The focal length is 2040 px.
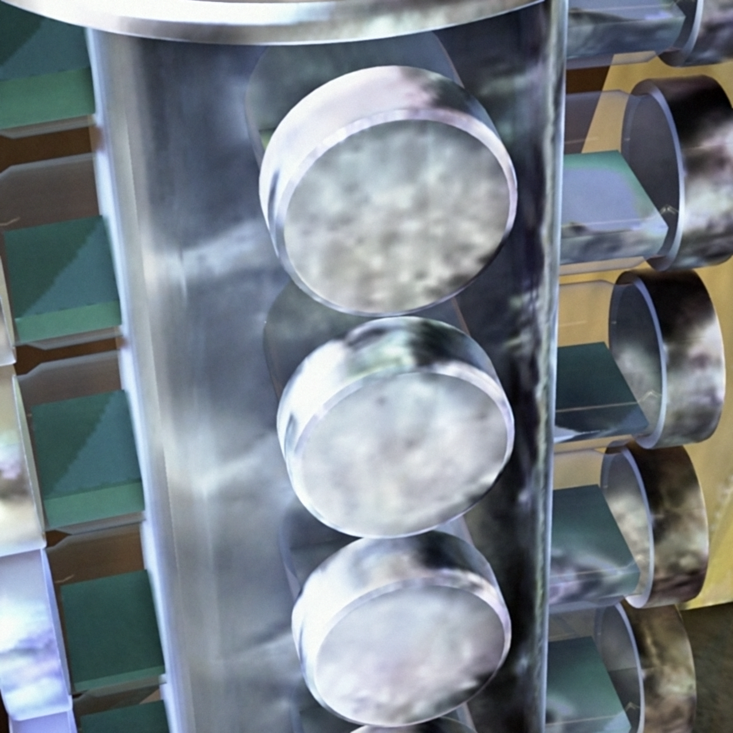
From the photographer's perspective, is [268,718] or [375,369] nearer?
[375,369]

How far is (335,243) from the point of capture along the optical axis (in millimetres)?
375

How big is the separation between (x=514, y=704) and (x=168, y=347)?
148 mm

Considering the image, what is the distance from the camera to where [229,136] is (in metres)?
0.41

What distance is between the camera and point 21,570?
1.698 feet

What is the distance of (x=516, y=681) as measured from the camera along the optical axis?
0.52 m

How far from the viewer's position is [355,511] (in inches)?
16.34

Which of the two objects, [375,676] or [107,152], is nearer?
[107,152]

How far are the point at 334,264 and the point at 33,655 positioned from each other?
179 mm

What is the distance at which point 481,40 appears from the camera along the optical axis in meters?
0.41

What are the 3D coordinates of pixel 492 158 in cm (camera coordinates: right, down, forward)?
(2.3, -3.8, 37.1)

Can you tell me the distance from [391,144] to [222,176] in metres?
0.06

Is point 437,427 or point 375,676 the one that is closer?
point 437,427

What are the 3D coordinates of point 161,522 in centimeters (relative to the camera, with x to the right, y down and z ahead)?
(-4.7, 3.6, 47.0)

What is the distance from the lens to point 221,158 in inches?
16.10

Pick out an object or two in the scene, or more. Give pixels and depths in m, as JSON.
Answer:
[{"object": "spice jar", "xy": [362, 391], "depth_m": 0.396}]

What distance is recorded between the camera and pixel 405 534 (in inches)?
16.62

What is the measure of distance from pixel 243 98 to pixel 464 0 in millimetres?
59
